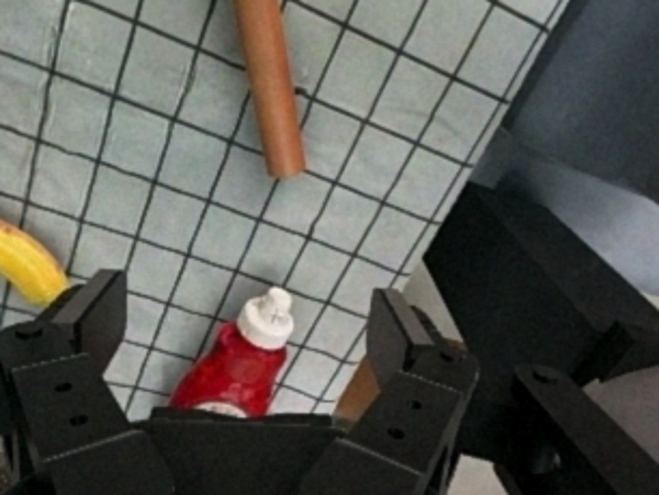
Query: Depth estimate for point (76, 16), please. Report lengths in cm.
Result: 28.0
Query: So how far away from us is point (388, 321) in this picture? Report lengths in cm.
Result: 13.6
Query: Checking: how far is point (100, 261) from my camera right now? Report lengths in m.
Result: 0.365
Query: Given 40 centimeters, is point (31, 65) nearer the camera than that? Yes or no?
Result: yes
